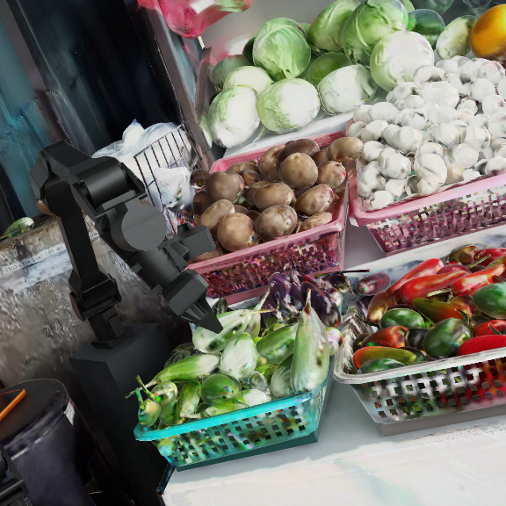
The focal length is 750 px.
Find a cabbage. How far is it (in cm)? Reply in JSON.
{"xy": [232, 124], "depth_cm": 166.3}
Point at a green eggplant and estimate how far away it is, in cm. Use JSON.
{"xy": [202, 336], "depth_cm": 103.3}
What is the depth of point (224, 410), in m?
0.955
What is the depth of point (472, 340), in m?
0.893
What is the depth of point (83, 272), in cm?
134.7
